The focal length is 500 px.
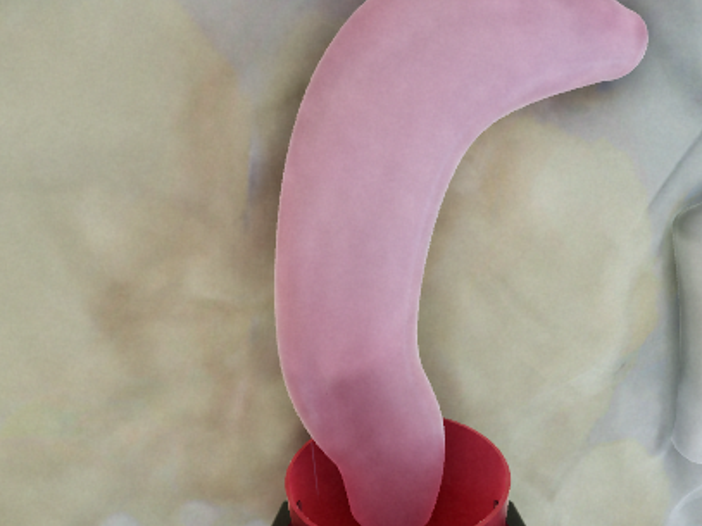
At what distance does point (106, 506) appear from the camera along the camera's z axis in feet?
0.634

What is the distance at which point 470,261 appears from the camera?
0.203 m

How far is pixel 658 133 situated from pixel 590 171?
0.032 meters

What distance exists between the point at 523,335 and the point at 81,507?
0.184 meters

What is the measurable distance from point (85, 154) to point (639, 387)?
0.258 m

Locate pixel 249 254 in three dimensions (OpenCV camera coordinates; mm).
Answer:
(-36, -3, 183)

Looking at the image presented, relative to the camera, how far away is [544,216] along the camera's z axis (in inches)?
7.91

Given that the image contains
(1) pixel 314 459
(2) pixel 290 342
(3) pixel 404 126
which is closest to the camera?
(3) pixel 404 126

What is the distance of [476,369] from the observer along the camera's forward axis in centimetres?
21.7

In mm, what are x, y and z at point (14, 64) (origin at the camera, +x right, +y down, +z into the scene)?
(-92, -55, 145)

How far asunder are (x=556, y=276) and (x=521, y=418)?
2.76 inches

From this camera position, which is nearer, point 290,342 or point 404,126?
point 404,126

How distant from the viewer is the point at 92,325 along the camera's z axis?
17.2 cm

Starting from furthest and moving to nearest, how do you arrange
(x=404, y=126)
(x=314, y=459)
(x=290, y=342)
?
(x=314, y=459) > (x=290, y=342) > (x=404, y=126)

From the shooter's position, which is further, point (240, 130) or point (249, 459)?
point (249, 459)

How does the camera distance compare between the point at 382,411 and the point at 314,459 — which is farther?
the point at 314,459

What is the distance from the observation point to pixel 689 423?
240 mm

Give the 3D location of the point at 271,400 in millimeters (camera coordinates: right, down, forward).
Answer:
(-31, 55, 204)

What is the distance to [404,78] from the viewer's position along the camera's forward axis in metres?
0.137

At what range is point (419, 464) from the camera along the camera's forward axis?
0.553 feet

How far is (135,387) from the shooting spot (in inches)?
7.25

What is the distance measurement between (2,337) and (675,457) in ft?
1.040

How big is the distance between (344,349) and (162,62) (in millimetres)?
100
